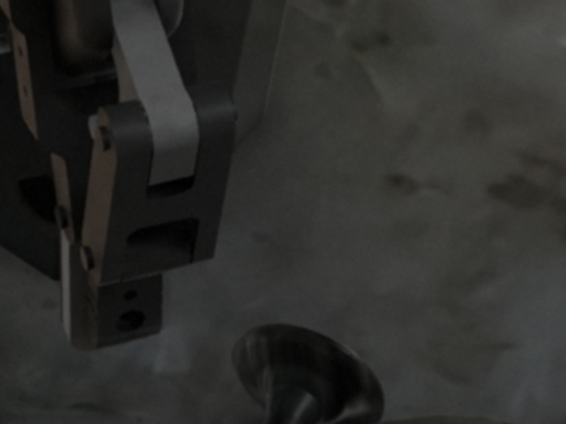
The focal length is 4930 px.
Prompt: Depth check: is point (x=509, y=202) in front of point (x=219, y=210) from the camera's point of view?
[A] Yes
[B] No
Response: [B]

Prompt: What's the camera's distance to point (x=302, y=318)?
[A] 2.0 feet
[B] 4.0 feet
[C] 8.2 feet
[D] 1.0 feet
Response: [B]

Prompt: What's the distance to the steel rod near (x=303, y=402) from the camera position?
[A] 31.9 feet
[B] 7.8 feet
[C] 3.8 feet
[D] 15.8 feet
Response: [C]

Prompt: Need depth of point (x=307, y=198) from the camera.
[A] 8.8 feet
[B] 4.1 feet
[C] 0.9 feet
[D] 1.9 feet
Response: [B]

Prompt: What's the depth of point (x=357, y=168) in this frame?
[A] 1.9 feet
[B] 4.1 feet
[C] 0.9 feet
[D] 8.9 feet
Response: [B]

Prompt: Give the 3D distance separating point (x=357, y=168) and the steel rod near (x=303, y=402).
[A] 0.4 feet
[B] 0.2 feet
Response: [A]

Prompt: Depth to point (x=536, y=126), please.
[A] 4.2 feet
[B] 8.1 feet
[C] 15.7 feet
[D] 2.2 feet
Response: [A]

